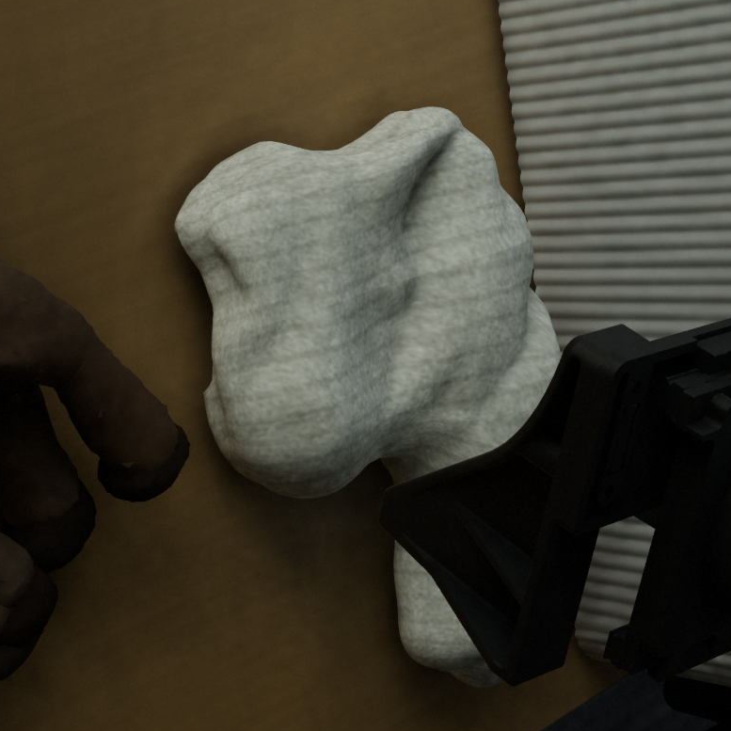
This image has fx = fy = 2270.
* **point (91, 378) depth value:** 65.4 cm
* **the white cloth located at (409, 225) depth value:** 74.4 cm
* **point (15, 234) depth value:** 68.5 cm
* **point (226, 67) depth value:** 73.9 cm
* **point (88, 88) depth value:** 70.2 cm
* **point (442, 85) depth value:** 80.7 cm
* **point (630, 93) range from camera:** 78.2 cm
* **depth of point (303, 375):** 70.8 cm
